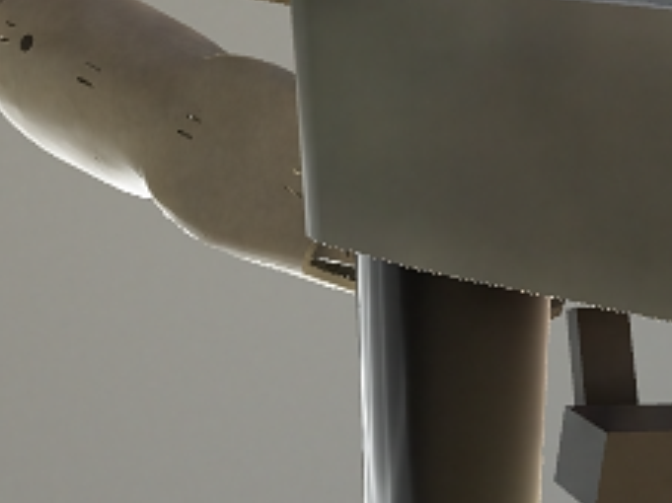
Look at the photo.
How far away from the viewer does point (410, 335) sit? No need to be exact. 0.12 m
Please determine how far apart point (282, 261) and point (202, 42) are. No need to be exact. 0.16 m
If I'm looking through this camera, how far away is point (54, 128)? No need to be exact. 0.48 m
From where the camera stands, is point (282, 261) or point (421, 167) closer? Point (421, 167)
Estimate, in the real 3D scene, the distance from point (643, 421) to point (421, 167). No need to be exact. 0.16 m
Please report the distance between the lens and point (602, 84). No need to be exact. 0.09 m
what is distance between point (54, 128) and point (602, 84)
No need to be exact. 0.43 m
